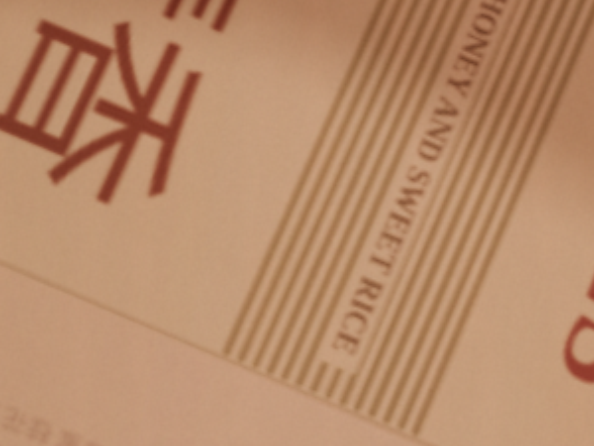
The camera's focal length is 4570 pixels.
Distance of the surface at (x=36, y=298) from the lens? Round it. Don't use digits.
fifty-five centimetres

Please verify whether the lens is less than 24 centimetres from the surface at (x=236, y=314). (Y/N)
N

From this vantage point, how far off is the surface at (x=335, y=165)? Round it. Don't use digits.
fifty-six centimetres

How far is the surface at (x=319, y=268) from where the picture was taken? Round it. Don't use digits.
fifty-six centimetres

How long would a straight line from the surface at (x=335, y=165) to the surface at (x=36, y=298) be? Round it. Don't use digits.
four centimetres

